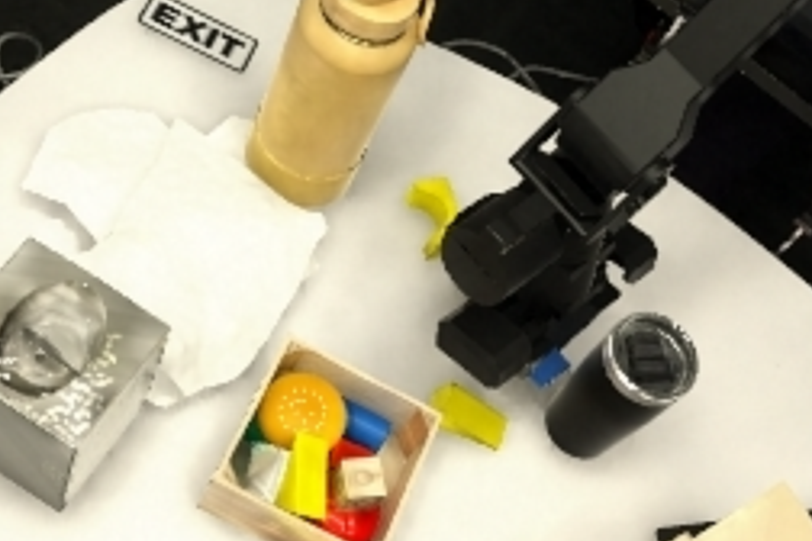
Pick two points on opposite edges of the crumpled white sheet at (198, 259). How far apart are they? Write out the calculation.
True span ≈ 14.5 cm
Opposite edges: (128, 202), (276, 322)
Span in pixels = √((276 - 128)² + (322 - 202)²) = 191 px
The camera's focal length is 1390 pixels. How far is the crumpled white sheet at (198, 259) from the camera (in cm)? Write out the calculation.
Distance = focal length · true span / span in pixels = 1390 · 14.5 / 191 = 105.5 cm
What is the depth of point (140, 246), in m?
1.03
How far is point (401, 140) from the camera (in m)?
1.21
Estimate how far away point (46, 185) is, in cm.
106.3
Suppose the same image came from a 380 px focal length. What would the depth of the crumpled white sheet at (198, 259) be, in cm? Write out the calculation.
Distance = focal length · true span / span in pixels = 380 · 14.5 / 191 = 28.8 cm
